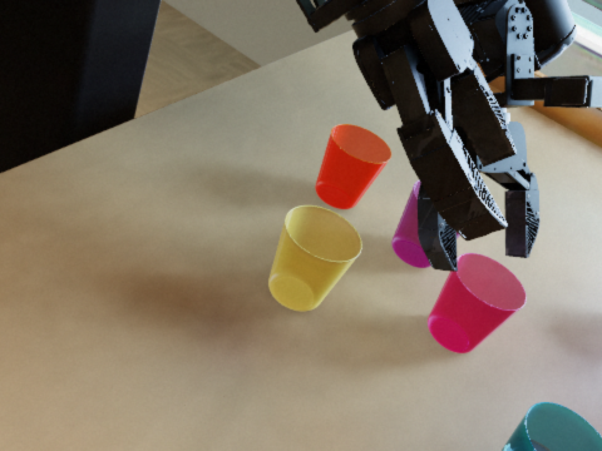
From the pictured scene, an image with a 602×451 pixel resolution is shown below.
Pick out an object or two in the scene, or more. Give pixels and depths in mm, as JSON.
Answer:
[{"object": "orange plastic cup", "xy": [356, 160], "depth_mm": 735}, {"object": "pink plastic cup", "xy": [453, 326], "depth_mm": 644}, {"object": "yellow plastic cup", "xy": [315, 272], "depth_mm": 585}]

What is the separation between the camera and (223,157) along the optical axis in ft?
2.603

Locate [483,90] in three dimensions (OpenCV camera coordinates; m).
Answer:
(0.132, -0.098, 0.470)

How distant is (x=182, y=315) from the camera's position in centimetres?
57.9

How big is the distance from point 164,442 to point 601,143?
1116 mm

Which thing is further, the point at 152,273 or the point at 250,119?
the point at 250,119

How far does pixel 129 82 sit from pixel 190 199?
0.272 meters

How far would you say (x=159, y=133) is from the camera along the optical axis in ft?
2.570

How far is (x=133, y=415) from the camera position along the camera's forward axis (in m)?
0.487

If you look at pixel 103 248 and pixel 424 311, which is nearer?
pixel 103 248

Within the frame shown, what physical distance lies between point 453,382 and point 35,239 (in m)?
0.421

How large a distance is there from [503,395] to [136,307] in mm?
371

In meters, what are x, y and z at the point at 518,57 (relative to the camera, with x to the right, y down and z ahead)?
(0.196, -0.152, 0.585)

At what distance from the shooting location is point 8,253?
0.560 m

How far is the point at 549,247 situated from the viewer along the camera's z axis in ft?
2.992

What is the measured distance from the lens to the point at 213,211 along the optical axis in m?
0.707

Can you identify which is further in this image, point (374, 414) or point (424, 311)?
point (424, 311)

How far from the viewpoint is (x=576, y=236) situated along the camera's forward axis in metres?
0.966
